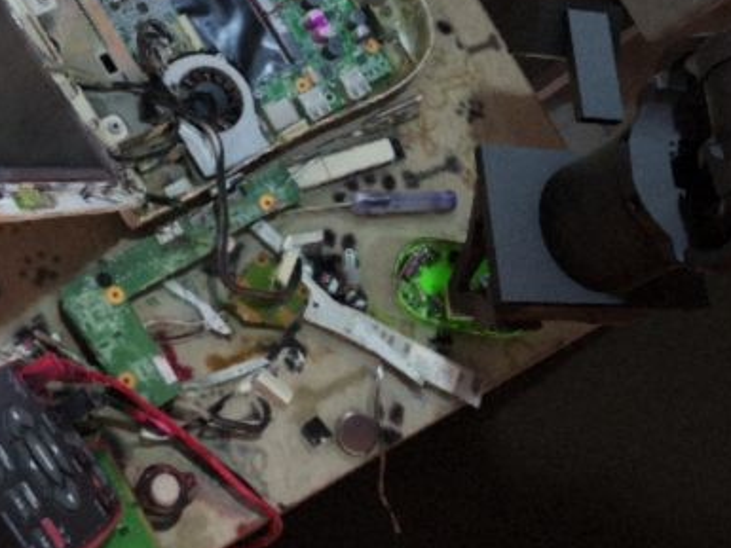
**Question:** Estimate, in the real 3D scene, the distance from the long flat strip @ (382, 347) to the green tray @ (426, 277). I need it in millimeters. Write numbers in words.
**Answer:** Forty-eight millimetres

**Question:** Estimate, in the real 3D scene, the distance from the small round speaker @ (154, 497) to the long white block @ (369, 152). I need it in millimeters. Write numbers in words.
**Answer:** One hundred ninety-seven millimetres

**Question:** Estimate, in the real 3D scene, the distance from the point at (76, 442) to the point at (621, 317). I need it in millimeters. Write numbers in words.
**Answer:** Two hundred thirty millimetres

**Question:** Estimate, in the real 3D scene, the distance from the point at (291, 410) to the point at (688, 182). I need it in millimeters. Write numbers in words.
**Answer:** Two hundred five millimetres

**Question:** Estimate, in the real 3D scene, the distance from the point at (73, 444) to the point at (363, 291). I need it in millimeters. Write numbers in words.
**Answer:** One hundred sixty-eight millimetres

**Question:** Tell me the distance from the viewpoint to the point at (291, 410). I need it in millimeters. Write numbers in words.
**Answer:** Six hundred seventy-six millimetres

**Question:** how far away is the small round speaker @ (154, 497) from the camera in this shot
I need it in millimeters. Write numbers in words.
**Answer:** Six hundred twenty-nine millimetres

